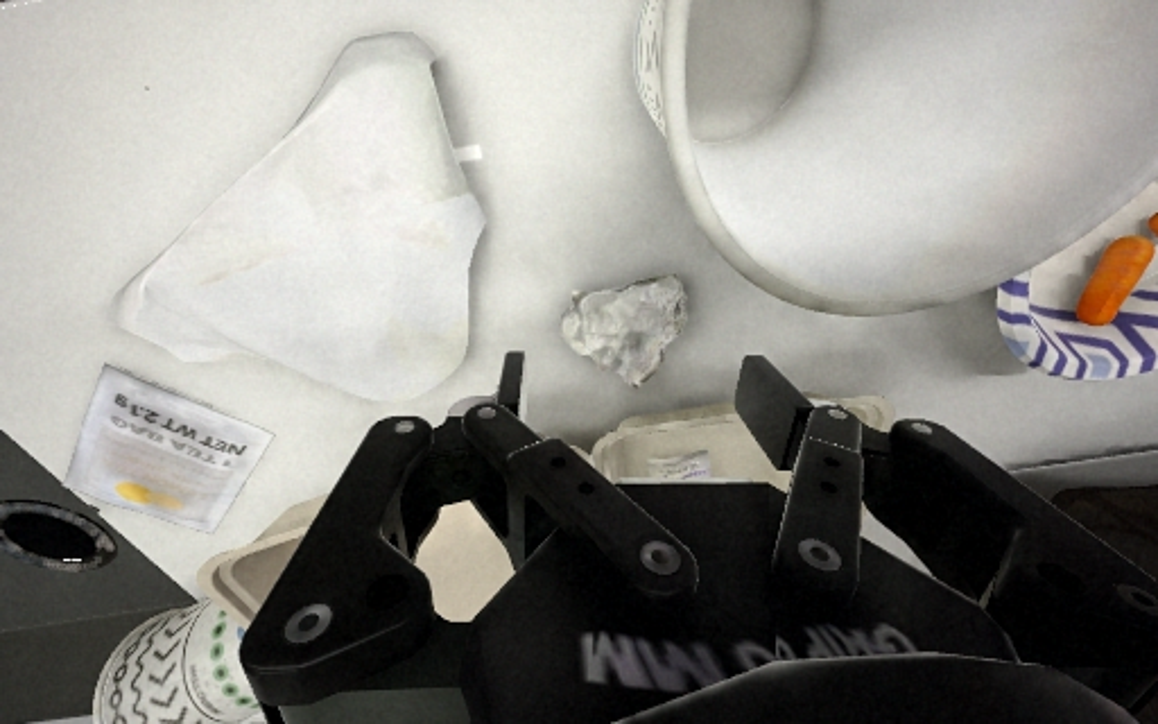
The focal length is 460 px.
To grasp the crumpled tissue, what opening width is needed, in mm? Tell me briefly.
That'd be about 45 mm.
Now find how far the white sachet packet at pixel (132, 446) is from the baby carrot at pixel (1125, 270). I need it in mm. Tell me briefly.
472 mm
